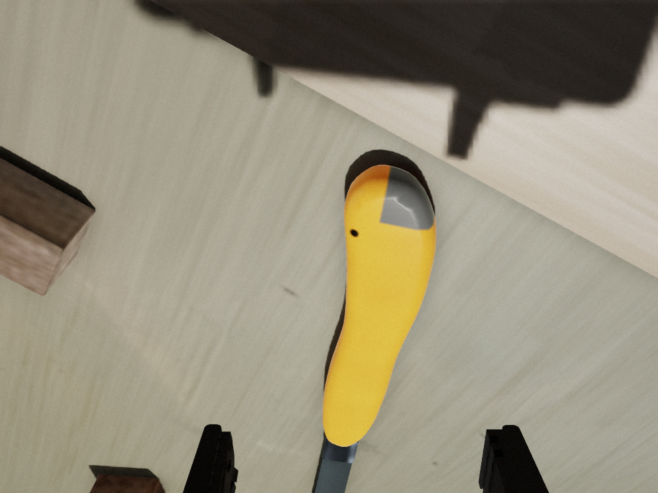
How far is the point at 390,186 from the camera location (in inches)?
8.62

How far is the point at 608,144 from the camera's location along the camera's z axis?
0.195 metres

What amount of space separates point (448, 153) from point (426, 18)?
4.3cm

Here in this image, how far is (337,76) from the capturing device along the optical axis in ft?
0.647

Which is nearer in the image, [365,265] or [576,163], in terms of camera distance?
[576,163]

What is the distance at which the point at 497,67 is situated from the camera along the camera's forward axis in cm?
18.7

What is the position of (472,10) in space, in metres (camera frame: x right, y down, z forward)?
(0.040, -0.066, 0.179)

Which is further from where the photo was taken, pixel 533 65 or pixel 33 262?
pixel 33 262

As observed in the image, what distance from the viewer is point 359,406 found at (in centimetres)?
28.7

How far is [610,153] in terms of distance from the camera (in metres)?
0.197

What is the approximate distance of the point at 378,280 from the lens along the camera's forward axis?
24.2cm

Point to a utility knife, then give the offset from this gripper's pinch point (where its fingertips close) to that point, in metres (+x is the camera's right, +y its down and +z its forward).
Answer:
(403,235), offset (0.019, -0.050, 0.084)

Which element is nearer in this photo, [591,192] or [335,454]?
[591,192]

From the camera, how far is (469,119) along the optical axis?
0.198m

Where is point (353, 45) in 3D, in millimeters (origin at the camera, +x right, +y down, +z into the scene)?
(7, -60, 191)

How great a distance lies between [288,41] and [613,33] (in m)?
0.092

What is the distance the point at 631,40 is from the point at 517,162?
47mm

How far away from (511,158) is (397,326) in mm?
84
